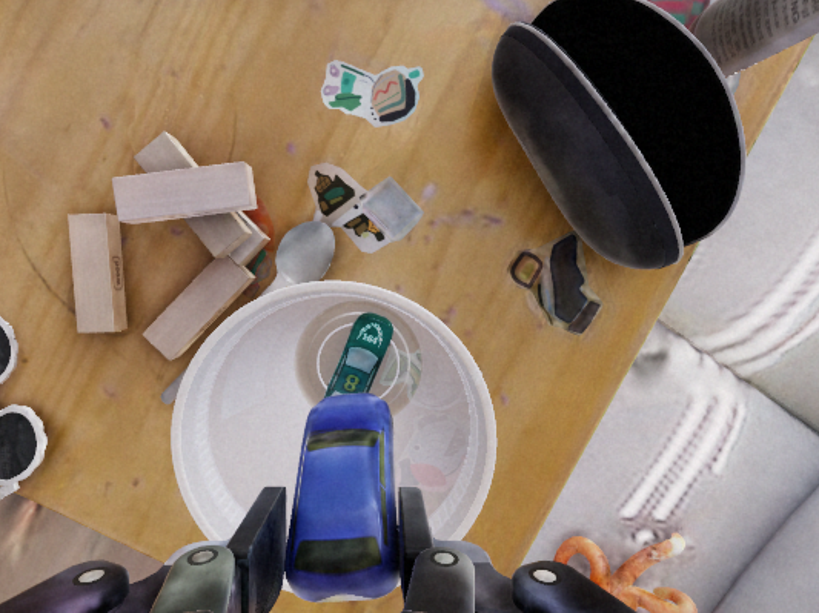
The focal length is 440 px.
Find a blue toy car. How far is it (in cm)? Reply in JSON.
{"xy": [334, 544], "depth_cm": 11.7}
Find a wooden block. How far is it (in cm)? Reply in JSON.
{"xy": [223, 238], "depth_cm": 26.2}
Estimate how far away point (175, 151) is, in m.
0.258
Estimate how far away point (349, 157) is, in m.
0.286
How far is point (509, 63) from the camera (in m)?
0.227
